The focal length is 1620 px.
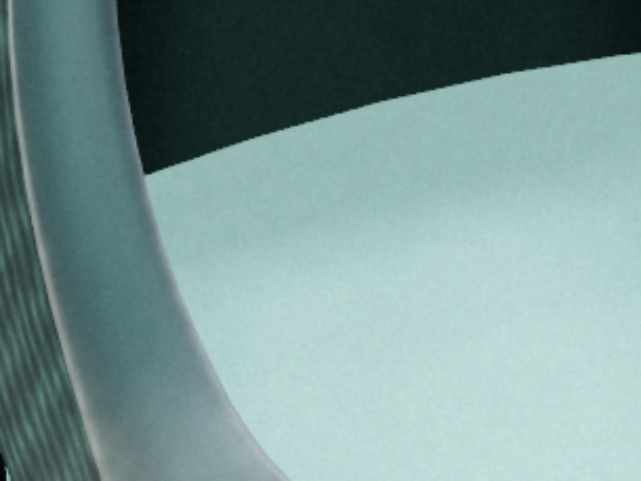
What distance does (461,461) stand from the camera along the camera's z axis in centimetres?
11.2

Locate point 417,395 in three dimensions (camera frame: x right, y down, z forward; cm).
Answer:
(0.7, 1.1, 11.6)

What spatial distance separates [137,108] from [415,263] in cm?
3.0

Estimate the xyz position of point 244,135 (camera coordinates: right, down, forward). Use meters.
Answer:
(-0.005, -0.007, 0.104)

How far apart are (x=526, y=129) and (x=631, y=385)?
0.089 feet

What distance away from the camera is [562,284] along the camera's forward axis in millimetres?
121

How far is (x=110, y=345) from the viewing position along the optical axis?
0.182 ft

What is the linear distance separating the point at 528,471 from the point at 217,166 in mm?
39

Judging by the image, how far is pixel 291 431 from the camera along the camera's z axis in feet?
0.377

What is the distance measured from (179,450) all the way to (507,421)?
72 millimetres

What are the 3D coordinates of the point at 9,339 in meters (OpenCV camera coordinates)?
(-0.013, 0.004, 0.067)

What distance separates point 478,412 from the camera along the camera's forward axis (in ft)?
0.375

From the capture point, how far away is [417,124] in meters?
0.134

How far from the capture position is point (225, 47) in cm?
10.1

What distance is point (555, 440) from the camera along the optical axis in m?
0.112

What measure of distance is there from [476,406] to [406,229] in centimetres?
1.8

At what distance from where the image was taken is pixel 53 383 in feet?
0.206
